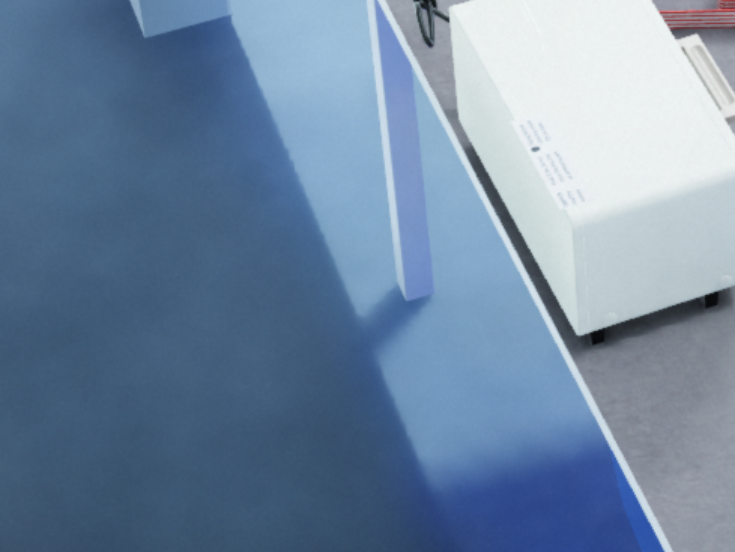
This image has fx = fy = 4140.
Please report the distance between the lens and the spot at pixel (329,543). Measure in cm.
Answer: About 517 centimeters.
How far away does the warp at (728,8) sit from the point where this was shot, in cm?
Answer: About 465 centimeters.
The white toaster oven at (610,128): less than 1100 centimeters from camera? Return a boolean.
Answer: True
